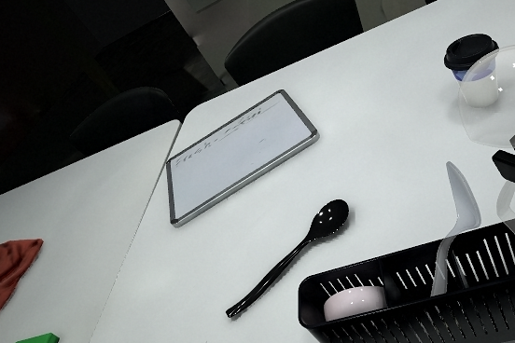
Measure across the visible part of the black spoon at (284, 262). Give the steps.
Actual size ≈ 24.4 cm
Endpoints: (231, 317), (345, 202)
Size in pixels = √((345 - 231)² + (317 - 202)²) = 162 px
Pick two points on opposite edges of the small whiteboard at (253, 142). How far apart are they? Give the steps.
Actual size ≈ 35.7 cm
Endpoints: (168, 197), (303, 112)
Size in pixels = √((303 - 168)² + (197 - 112)²) = 160 px
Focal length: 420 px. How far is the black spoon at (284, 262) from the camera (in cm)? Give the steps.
Distance = focal length × actual size / size in pixels = 420 × 24.4 / 162 = 63.3 cm
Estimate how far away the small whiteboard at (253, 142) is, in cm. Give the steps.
Distance = focal length × actual size / size in pixels = 420 × 35.7 / 160 = 93.7 cm
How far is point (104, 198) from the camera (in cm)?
113.5
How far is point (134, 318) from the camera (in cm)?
73.1
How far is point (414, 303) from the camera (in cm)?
39.3
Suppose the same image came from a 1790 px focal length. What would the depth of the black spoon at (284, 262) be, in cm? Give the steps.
Distance = focal length × actual size / size in pixels = 1790 × 24.4 / 162 = 269.6 cm
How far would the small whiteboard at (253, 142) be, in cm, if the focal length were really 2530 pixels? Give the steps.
Distance = focal length × actual size / size in pixels = 2530 × 35.7 / 160 = 564.5 cm
